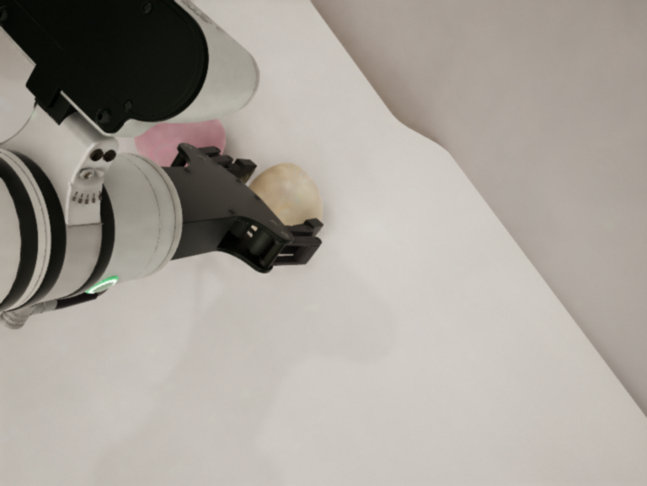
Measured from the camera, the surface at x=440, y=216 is 46.3 centimeters away.
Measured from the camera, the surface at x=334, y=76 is 51.7 centimeters away.
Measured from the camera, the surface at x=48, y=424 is 35.0 centimeters away.
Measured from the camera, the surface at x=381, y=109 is 50.7 centimeters away.
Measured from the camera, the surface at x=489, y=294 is 43.6 centimeters away.
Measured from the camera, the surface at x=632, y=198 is 35.3 centimeters away.
